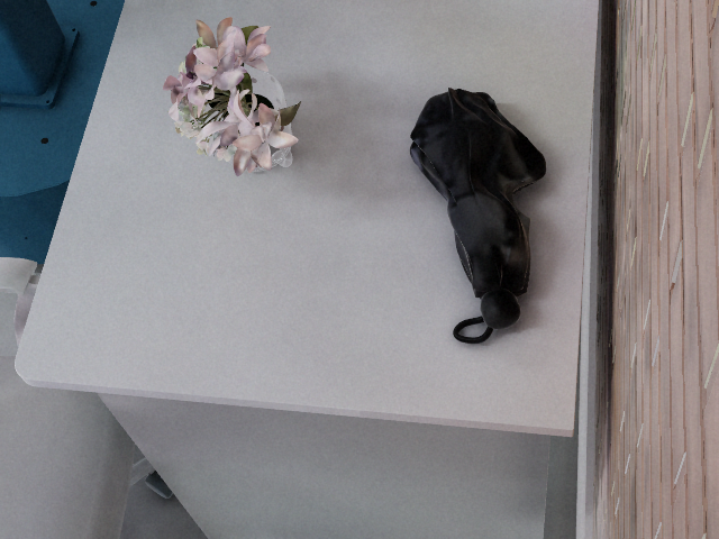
In this image, the depth of point (393,261) is roughly 1.3 metres.
The camera depth at the pink artificial flower bouquet @ (227,78) is 1.2 metres.
The nearer to the camera, of point (94,161) and point (681,239), is point (681,239).
The real-world distance between point (575,252) and the pink artificial flower bouquet @ (227,78) is approximately 0.4 metres.
Of the black folded umbrella @ (476,152) and point (12,331), the one with the larger depth is point (12,331).
